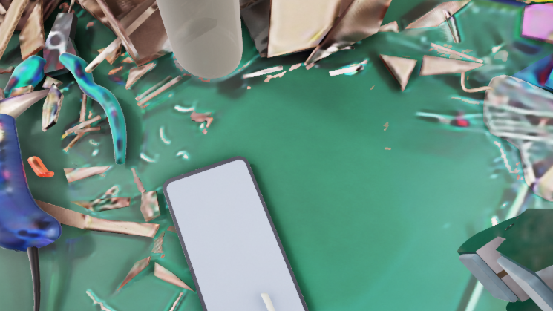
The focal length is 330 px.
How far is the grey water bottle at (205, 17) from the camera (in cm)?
26.1
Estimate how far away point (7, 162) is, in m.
0.24
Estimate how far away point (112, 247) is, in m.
0.26
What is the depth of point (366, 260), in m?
0.28
